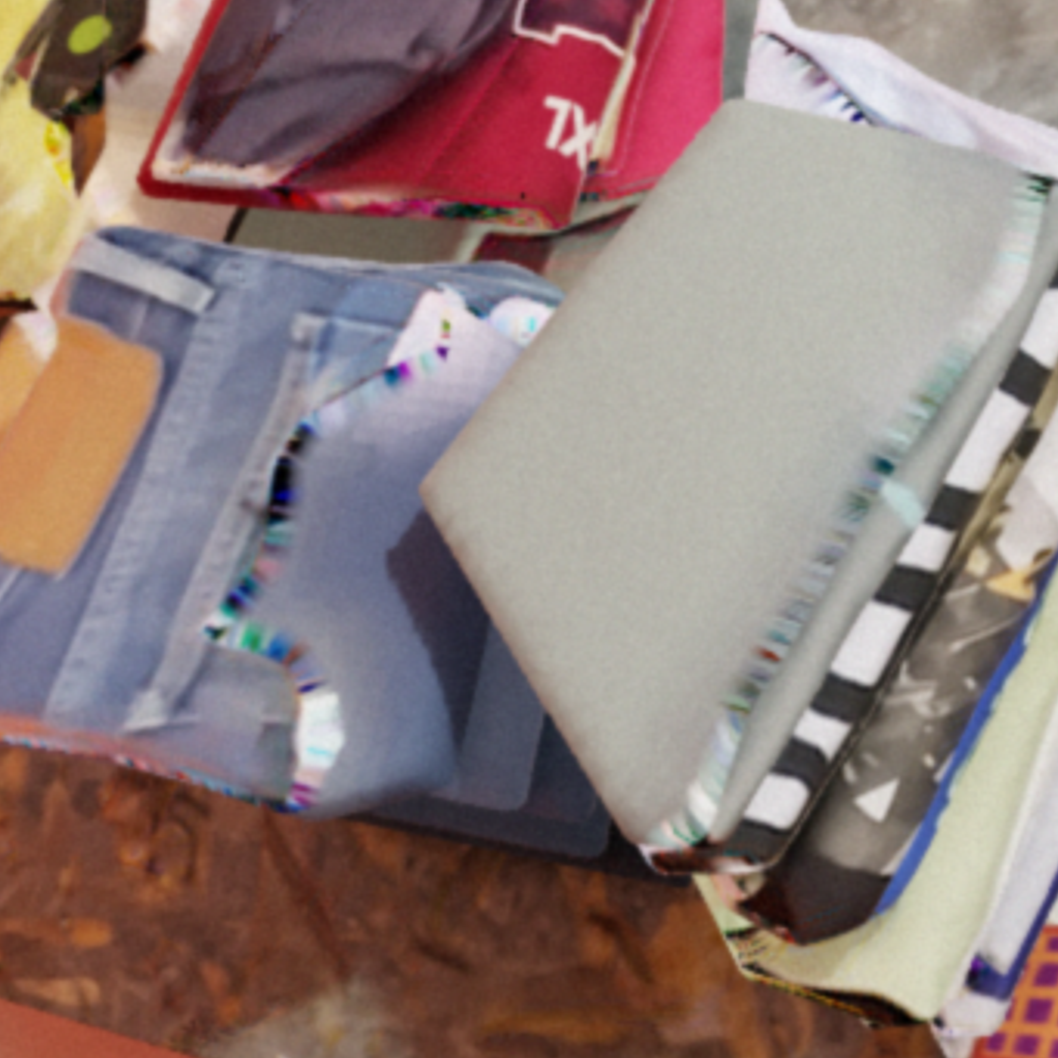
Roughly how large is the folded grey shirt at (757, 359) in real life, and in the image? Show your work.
Real size ≈ 21.9 cm
Endpoints: (546, 709), (897, 130)
Size in pixels = √((897 − 546)² + (709 − 130)²) = 677 px
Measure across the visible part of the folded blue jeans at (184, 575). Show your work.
Real size ≈ 20.2 cm
Endpoints: (141, 772), (256, 255)
Size in pixels = √((256 − 141)² + (772 − 255)²) = 530 px
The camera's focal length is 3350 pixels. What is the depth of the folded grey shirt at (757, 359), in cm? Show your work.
Distance = focal length × real size / size in pixels = 3350 × 21.9 / 677 = 108.4 cm
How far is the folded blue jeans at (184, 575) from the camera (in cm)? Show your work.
Distance = focal length × real size / size in pixels = 3350 × 20.2 / 530 = 127.7 cm
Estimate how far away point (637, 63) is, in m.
1.381
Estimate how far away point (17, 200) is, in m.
1.474
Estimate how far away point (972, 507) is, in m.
1.082
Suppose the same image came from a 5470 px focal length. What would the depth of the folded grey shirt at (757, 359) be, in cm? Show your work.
Distance = focal length × real size / size in pixels = 5470 × 21.9 / 677 = 176.9 cm
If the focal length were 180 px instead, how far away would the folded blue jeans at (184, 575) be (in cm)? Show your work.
Distance = focal length × real size / size in pixels = 180 × 20.2 / 530 = 6.9 cm
